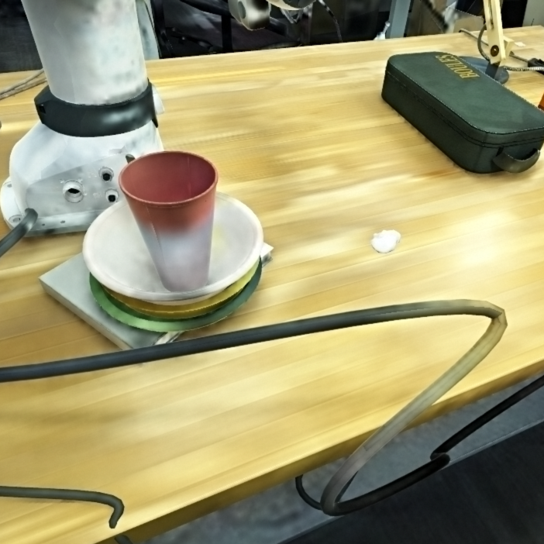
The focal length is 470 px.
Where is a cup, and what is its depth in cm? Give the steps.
Position in the image: (175, 249)
Edge pixels: (156, 151), (209, 272)
Size in the image = √((209 - 156)² + (272 - 151)²) = 132 px
Physical size ≈ 12.7 cm
Depth = focal length · physical size / size in the image = 470 · 12.7 / 132 = 45.2 cm
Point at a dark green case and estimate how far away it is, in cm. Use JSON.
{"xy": [473, 122], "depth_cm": 73.1}
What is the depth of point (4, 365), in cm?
45.9
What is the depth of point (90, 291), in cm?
50.6
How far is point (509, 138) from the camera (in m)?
0.726
